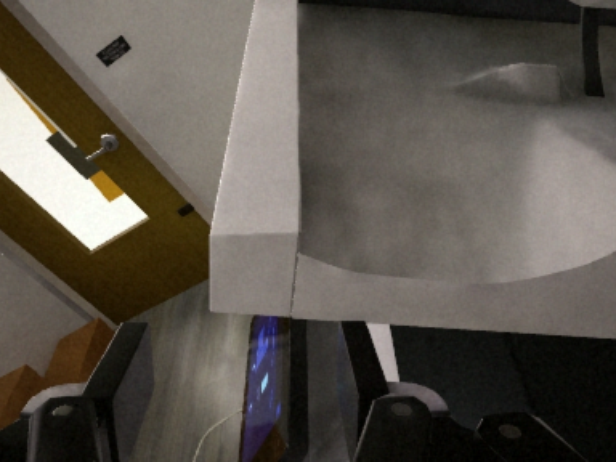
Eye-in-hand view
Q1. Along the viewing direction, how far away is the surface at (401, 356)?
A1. 524 mm

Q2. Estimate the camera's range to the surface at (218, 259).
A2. 176 mm

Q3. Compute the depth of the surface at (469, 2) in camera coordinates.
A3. 459 mm

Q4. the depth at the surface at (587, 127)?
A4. 278 mm

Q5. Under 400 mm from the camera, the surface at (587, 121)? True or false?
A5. true

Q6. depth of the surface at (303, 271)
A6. 177 mm

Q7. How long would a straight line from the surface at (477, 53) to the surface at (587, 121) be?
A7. 125 mm

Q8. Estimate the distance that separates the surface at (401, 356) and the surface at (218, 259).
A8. 383 mm

